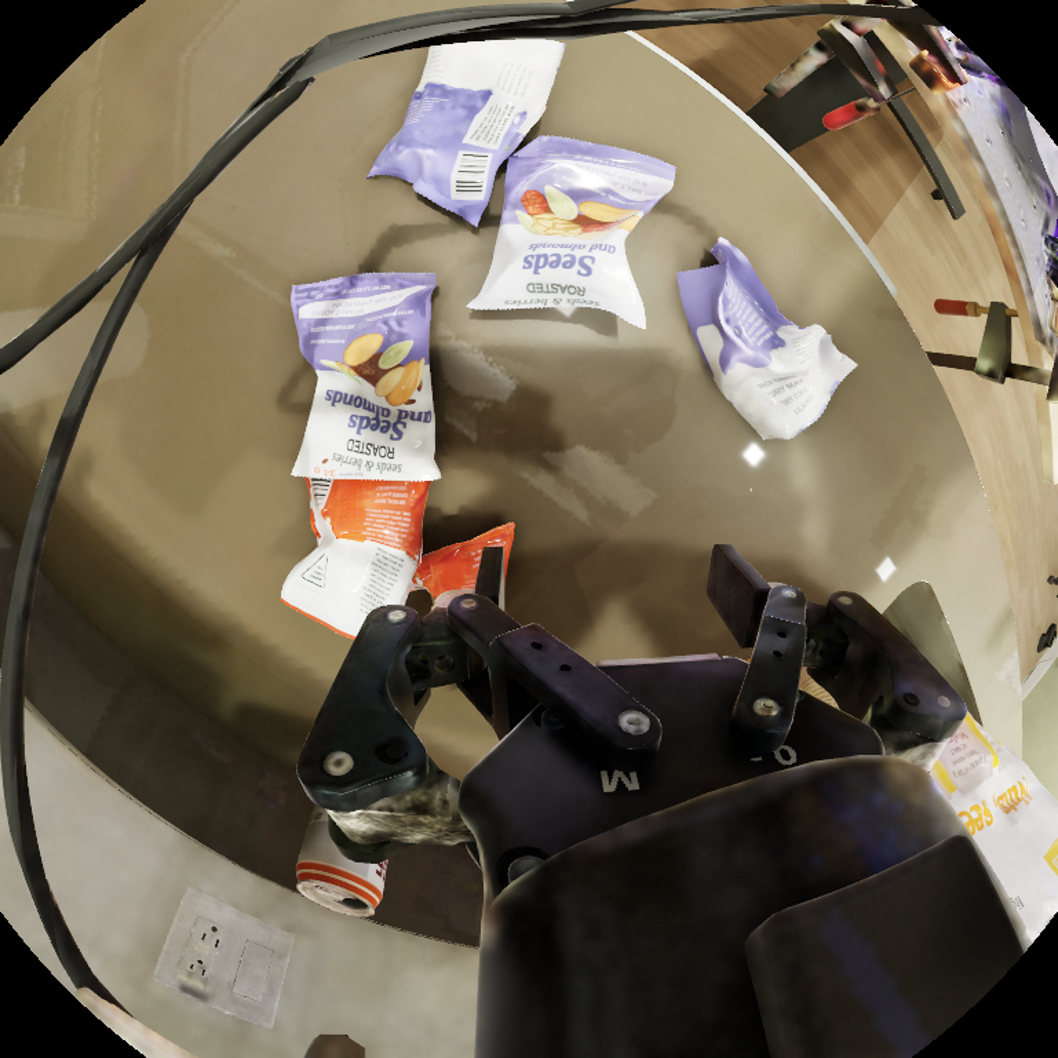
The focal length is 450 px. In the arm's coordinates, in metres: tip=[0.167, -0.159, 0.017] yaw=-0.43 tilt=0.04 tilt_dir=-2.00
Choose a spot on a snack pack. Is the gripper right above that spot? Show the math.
Snack pack: pixel (770, 364)
Spot straight below the gripper: (582, 491)
Offset right in the picture ≈ 0.084 m
Offset up in the picture ≈ 0.077 m
Picture right, in the arm's axes = (cos(yaw), sin(yaw)) = (cos(-0.43), sin(-0.43)) = (0.909, -0.417)
Picture up, in the arm's axes = (-sin(yaw), cos(yaw)) = (0.417, 0.909)
Move = offset right × picture right + offset up × picture up = 0.084 × (0.909, -0.417) + 0.077 × (0.417, 0.909) = (0.108, 0.035) m
Target = tip + move = (0.167, -0.159) + (0.108, 0.035) = (0.275, -0.124) m
Length of the move = √(0.108² + 0.035²) = 0.114 m
Lined up (within 0.02 m)? 0.114 ≥ 0.02, so no
